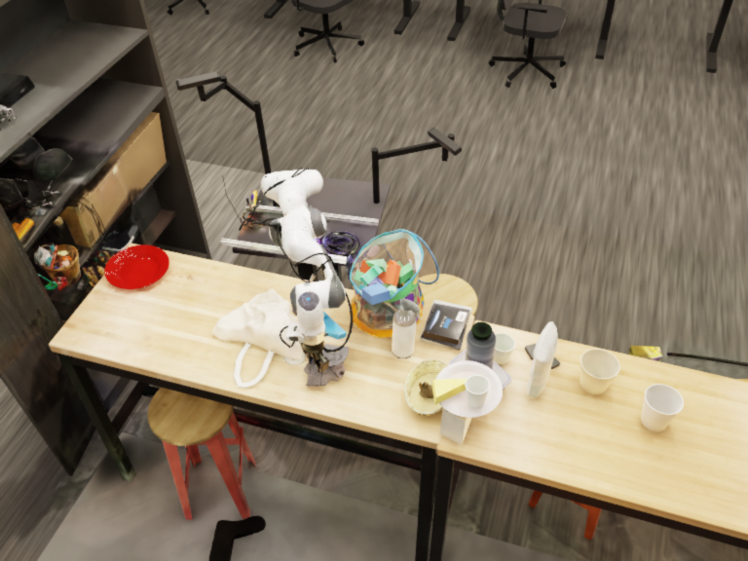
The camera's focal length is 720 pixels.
Could you estimate how far the white bag at (537, 381) is from the camera? Roughly is fine. Reply in plain English.
=> The camera sees the white bag at (537, 381) at a depth of 8 ft.
How far from the camera would you say the white cloth bag at (263, 331) is? Roughly is fine. Reply in plain English.
=> The distance between the lens and the white cloth bag at (263, 331) is 9 ft.
Would the black box at (444, 324) go between two walls 0.21 ft apart?
=> no
